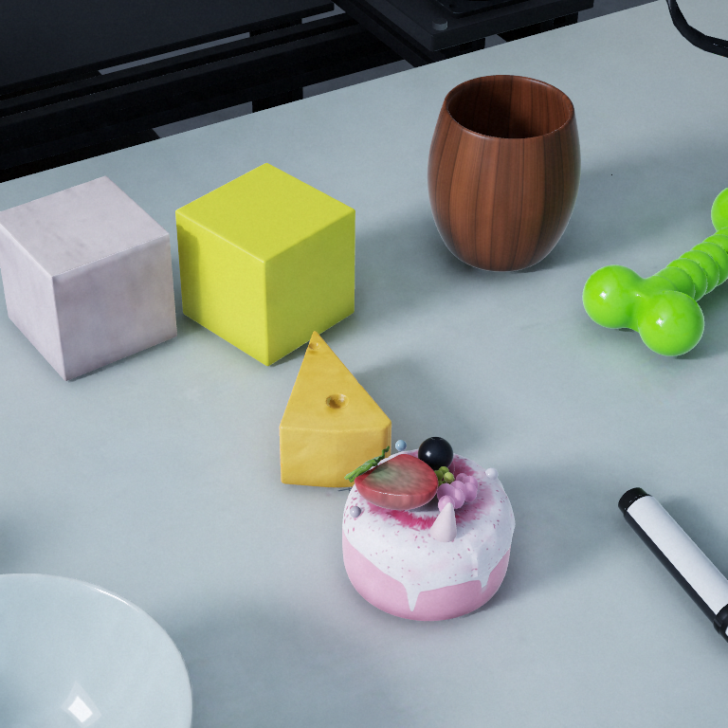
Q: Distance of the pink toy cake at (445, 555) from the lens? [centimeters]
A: roughly 60.0 cm
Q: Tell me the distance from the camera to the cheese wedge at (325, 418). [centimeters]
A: roughly 66.2 cm
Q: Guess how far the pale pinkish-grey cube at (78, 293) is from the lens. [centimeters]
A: roughly 70.5 cm
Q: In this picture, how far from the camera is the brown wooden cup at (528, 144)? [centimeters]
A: roughly 74.5 cm
